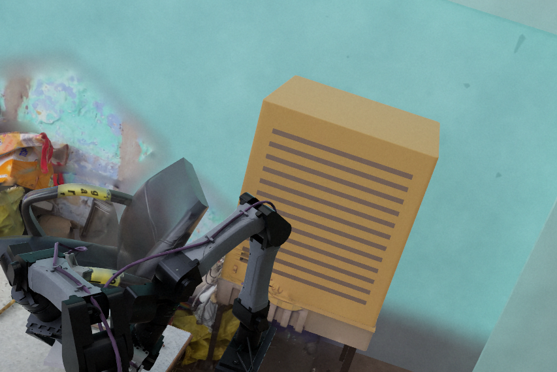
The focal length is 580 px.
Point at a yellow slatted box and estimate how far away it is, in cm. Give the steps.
Position in the image: (339, 210)
Endpoints: (285, 328), (361, 96)
Span in the image = √((361 - 285)² + (328 - 96)²) = 244 px
Real span ≈ 94.1 cm
Distance from the camera = focal length · real span / span in the image = 580 · 94.1 / 244 = 223.7 cm
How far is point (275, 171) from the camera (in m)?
2.051
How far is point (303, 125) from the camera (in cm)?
197.5
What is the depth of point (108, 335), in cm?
94.2
